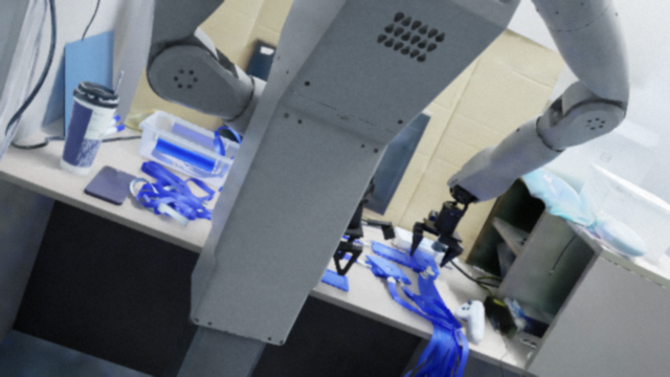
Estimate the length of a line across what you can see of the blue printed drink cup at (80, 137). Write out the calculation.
Actual size: about 6.9 cm
Opposite edges: (66, 133), (100, 143)
Size in the image = sqrt((100 - 66)^2 + (143 - 133)^2) = 35 px
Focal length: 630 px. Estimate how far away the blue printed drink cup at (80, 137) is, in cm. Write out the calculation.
Depth = focal length * actual size / size in the image = 630 * 6.9 / 35 = 124.2 cm
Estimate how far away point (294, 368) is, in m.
1.998
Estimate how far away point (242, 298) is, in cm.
101.4
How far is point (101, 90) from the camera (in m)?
1.286
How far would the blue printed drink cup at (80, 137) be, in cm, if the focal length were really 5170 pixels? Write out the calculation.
Depth = focal length * actual size / size in the image = 5170 * 6.9 / 35 = 1019.2 cm
